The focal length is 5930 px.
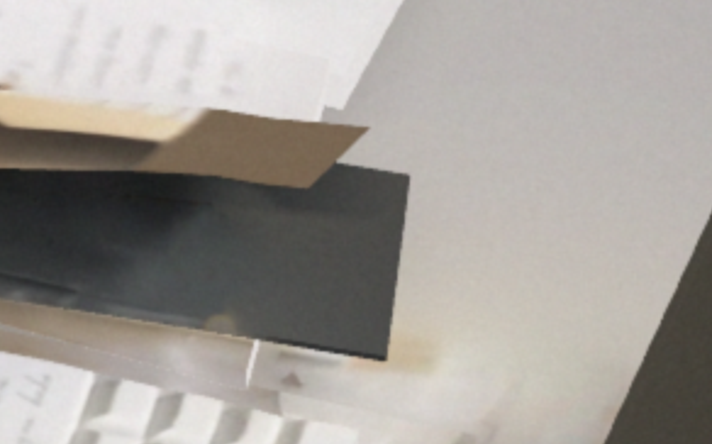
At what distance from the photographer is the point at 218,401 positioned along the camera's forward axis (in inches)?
98.42

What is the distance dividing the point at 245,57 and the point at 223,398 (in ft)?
0.690

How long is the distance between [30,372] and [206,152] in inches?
5.16

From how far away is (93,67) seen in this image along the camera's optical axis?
2.659 metres

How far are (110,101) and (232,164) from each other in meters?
0.097

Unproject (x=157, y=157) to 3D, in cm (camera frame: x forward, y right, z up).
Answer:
(254.7, -8.5, 2.8)

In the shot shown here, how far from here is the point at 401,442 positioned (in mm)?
2509

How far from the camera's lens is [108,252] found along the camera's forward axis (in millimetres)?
2556

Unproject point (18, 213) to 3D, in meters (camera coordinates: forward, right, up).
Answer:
(2.572, -0.147, 0.004)

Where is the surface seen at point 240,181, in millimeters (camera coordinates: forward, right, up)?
(2598, -51, 18)

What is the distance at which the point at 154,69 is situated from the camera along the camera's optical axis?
8.733ft

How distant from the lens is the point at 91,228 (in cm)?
256.8

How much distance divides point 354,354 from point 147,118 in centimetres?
16.0

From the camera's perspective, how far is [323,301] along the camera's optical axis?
2.542 metres

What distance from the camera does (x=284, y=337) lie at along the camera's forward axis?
252.2 cm

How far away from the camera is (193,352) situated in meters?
2.526

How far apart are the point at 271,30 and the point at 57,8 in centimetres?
9.9

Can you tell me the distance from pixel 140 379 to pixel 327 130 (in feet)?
0.513
